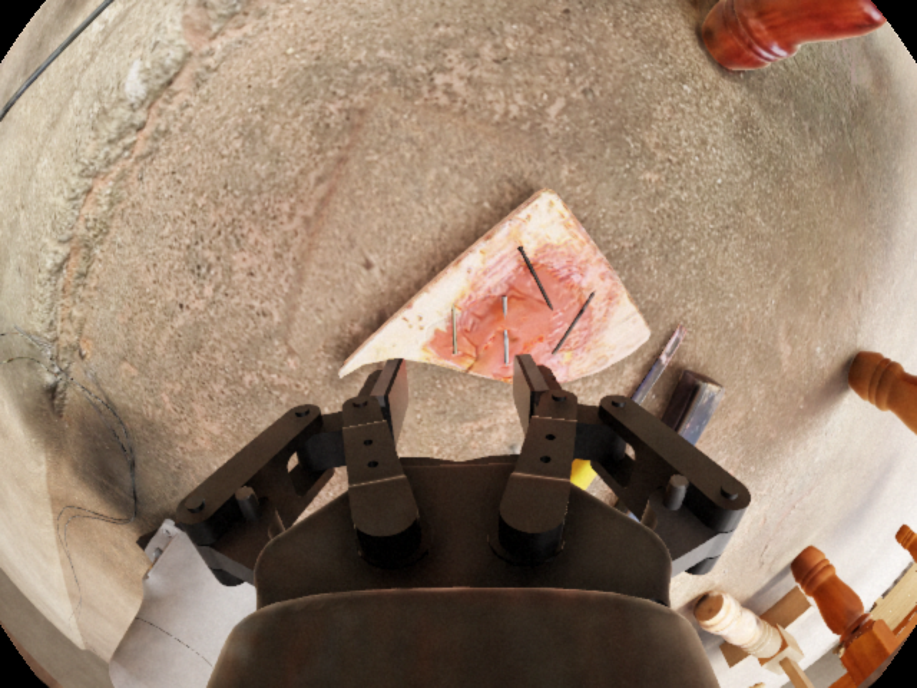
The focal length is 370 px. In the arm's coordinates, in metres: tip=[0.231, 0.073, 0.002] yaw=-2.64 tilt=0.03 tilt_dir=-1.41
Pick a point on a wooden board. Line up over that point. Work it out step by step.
Wooden board: at (615, 334)
Where the gripper would land: (458, 324)
Error right in the picture ≈ 0.110 m
Error up in the picture ≈ -0.011 m
Picture right, in the arm's axes = (cos(yaw), sin(yaw)) = (cos(-2.64), sin(-2.64)) = (-0.877, -0.481)
Picture up, in the arm's axes = (-sin(yaw), cos(yaw)) = (0.481, -0.877)
Move = error right × picture right + error up × picture up = 0.110 × (-0.877, -0.481) + (-0.011) × (0.481, -0.877) = (-0.102, -0.043) m
Target = tip + move = (0.231, 0.073) + (-0.102, -0.043) = (0.129, 0.030) m
Length of the move = √((-0.102)² + (-0.043)²) = 0.111 m
Lined up before moving (within 0.02 m)? 0.111 ≥ 0.02, so no
